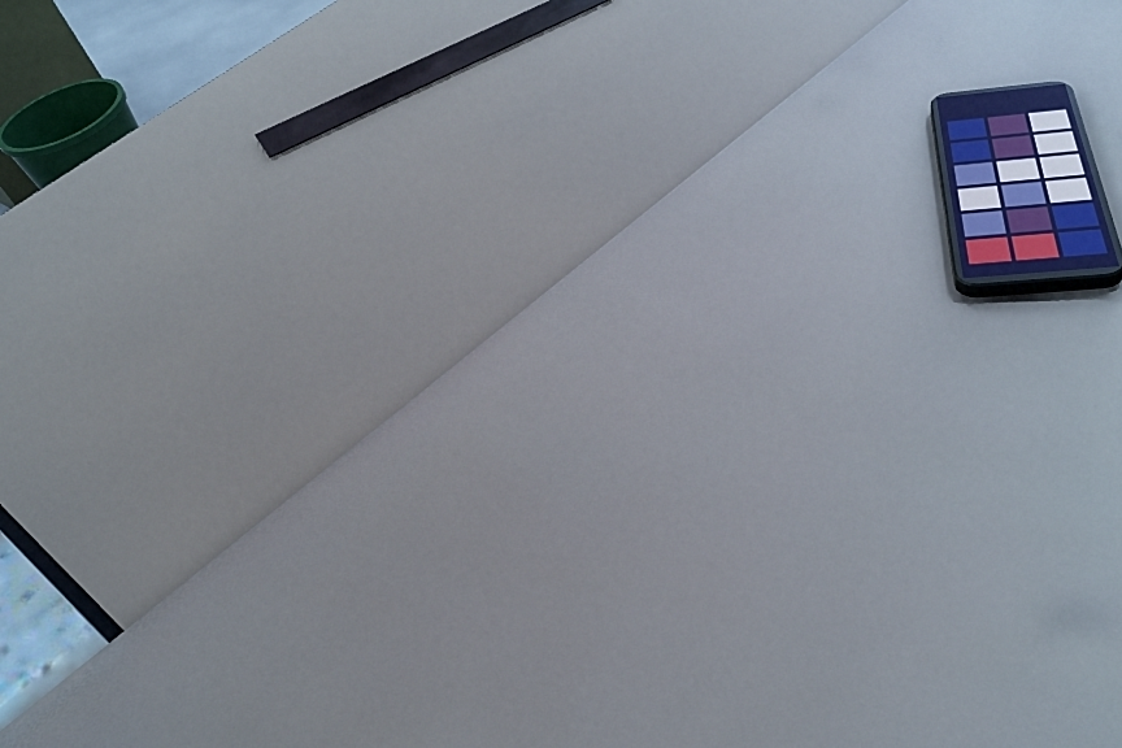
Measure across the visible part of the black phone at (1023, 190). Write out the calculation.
Actual size ≈ 7.6 cm
Endpoints: (942, 202), (1101, 180)
Apparent size = √((1101 − 942)² + (202 − 180)²) = 161 px
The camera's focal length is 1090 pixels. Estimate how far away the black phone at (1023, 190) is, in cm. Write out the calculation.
Depth = focal length × actual size ÷ apparent size = 1090 × 7.6 ÷ 161 = 51.5 cm
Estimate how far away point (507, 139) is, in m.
0.68
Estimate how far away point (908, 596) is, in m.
0.41
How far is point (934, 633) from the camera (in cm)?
39.3
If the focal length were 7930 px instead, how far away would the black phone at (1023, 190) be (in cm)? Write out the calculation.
Depth = focal length × actual size ÷ apparent size = 7930 × 7.6 ÷ 161 = 374.3 cm
